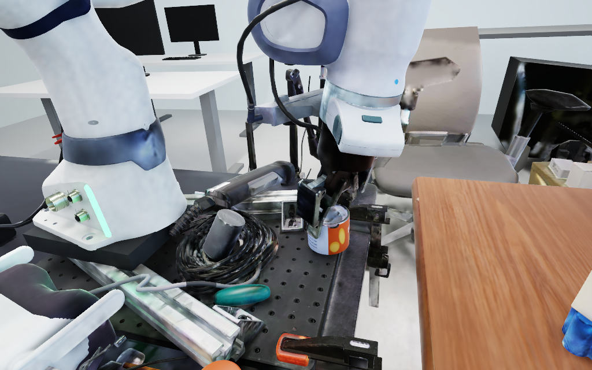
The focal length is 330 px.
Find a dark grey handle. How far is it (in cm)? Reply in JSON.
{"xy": [247, 184], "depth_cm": 55.4}
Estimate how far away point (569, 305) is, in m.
0.349
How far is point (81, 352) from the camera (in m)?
0.321
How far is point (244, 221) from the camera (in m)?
0.484
